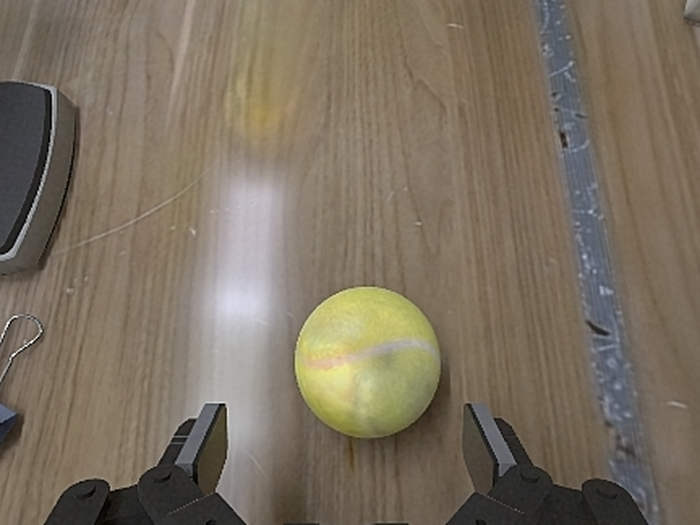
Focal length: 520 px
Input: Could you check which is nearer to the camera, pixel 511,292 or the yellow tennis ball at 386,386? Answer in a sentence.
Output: The nearer one is the yellow tennis ball at 386,386.
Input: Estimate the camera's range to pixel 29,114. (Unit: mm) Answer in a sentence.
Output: Its depth is about 287 millimetres.
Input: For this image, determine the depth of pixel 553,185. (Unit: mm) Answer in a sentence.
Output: The depth is 302 millimetres.
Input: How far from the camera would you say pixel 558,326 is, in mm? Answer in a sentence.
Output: I'd say 282 millimetres.
